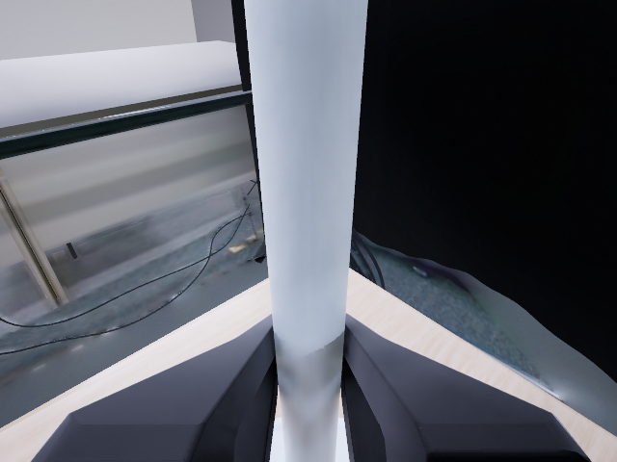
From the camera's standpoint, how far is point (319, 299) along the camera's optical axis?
3.16 inches

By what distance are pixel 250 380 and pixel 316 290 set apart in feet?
0.07

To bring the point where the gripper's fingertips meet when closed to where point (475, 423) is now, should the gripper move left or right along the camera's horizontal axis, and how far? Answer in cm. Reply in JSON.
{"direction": "right", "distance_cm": 2.0}

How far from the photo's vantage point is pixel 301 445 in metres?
0.12

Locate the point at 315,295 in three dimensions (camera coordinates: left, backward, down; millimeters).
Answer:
(-2, -79, 14)

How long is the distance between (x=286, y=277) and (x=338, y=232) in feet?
0.05

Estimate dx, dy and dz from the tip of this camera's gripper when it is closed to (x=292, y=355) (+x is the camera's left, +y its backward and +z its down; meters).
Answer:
(0.004, 0.028, -0.001)

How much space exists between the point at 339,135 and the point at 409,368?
4.2 cm

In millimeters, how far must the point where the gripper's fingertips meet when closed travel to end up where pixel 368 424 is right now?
35

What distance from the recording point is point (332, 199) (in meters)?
0.07

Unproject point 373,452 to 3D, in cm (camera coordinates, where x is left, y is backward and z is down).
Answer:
(-1.6, -8.9, 5.5)

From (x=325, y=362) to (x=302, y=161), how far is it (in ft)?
0.18

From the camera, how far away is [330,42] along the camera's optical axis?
0.05 meters

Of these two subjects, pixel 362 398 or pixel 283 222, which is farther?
pixel 362 398

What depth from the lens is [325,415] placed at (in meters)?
0.11

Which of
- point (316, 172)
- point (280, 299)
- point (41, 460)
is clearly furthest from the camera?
point (280, 299)

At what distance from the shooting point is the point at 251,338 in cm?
8.4

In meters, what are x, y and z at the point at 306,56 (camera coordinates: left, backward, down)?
(0.000, -0.053, -0.026)

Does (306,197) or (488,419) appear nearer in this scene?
(488,419)

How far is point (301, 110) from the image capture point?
57 mm

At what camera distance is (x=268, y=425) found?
0.307ft

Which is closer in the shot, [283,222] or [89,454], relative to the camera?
[89,454]

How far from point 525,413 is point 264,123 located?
57 millimetres

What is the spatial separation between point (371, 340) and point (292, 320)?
1.9cm

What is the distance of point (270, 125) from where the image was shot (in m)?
0.06

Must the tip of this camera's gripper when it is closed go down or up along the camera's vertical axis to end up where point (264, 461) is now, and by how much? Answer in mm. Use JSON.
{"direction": "down", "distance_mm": 23}

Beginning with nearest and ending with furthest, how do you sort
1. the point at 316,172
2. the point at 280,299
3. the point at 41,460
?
1. the point at 41,460
2. the point at 316,172
3. the point at 280,299
